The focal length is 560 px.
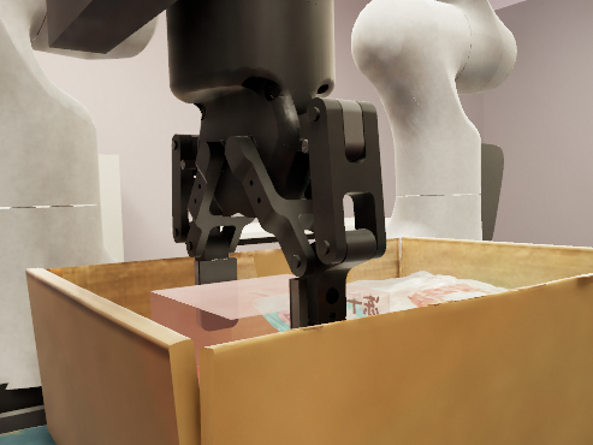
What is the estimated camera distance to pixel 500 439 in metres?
0.273

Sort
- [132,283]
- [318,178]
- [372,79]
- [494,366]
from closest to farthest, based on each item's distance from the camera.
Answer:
[318,178] < [494,366] < [132,283] < [372,79]

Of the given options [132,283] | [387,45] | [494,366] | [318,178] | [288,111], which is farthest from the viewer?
[387,45]

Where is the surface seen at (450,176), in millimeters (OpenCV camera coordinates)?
(192, -57, 703)

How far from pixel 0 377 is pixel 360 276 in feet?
1.064

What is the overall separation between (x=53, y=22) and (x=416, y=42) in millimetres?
501

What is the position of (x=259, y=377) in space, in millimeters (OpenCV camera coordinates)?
(-12, 51, 185)

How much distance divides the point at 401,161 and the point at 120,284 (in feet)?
1.432

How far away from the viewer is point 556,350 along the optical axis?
29.4 centimetres

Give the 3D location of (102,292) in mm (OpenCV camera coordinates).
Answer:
(-142, 52, 408)

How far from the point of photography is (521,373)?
0.276m

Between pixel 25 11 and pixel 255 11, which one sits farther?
pixel 25 11

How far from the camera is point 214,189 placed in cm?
26.7

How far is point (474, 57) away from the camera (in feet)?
2.347

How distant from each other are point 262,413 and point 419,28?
0.573 meters

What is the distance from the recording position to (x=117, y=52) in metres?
0.532

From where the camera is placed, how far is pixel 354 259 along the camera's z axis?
7.96 inches

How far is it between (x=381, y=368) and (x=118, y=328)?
0.103 m

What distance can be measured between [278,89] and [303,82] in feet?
0.037

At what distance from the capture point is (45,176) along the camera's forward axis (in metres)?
0.443

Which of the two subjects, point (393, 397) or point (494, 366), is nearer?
point (393, 397)

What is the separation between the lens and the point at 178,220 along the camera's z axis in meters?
0.305

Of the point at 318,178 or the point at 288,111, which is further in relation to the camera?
the point at 288,111
